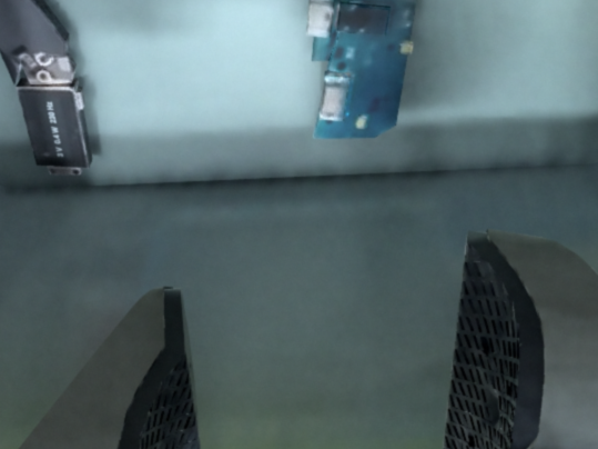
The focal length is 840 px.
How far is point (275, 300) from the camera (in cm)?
17.5
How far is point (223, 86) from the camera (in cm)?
18.8
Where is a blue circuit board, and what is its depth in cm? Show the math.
Pixel: (361, 101)
Edge pixels: (312, 42), (412, 50)
Apparent size = sqrt((412 - 312)^2 + (50 - 42)^2) = 100 px
Real size ≈ 2.1 cm
Distance from the camera = focal length * real size / apparent size = 840 * 2.1 / 100 = 17.6 cm
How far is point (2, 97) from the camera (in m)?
0.19
